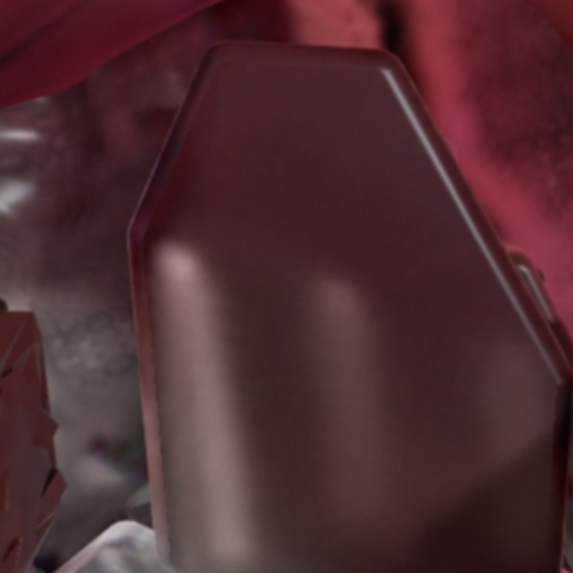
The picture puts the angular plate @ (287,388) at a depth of 2.8 inches.
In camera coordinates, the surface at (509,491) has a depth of 2.8 inches.
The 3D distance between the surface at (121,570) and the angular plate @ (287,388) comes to 1.0 inches.
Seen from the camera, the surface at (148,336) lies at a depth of 2.8 inches.
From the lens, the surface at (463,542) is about 2.9 inches away.
